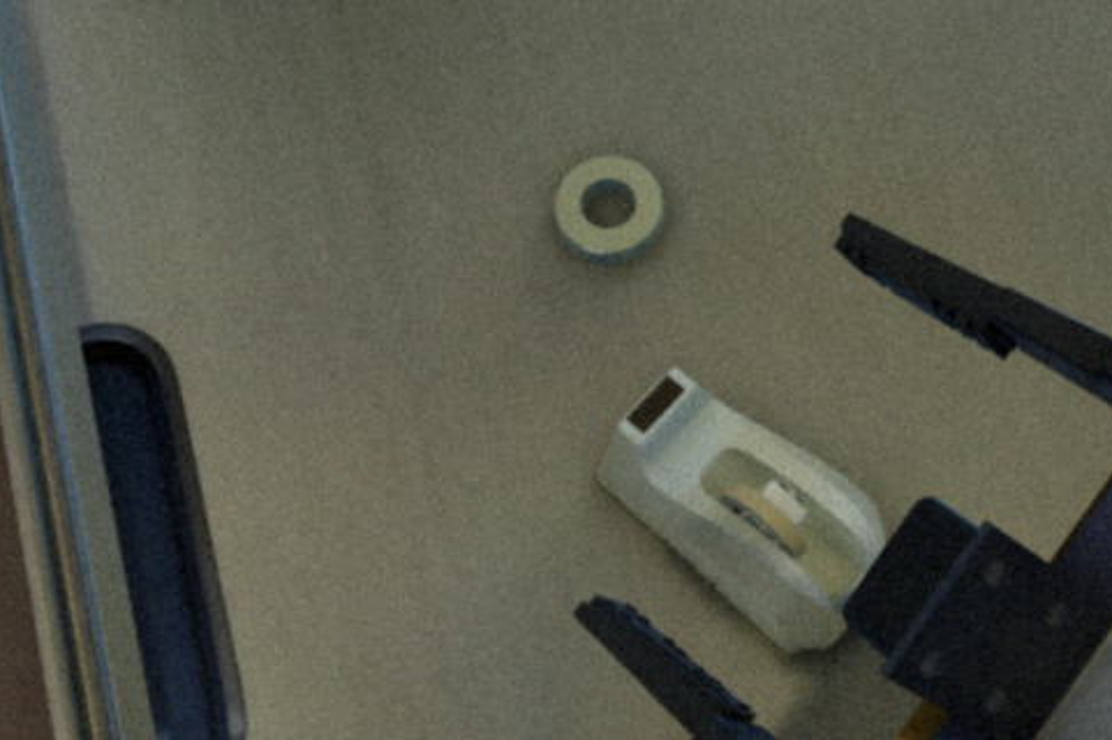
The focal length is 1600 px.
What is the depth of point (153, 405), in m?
0.673
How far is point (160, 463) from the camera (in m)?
0.664
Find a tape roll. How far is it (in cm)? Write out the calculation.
Location: (623, 237)
Edges: (609, 157), (609, 265)
Size in the image = 265 - 157 = 108 px
Actual size ≈ 4.9 cm
Distance = focal length · actual size / size in the image = 1600 · 4.9 / 108 = 72.6 cm
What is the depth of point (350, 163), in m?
0.712
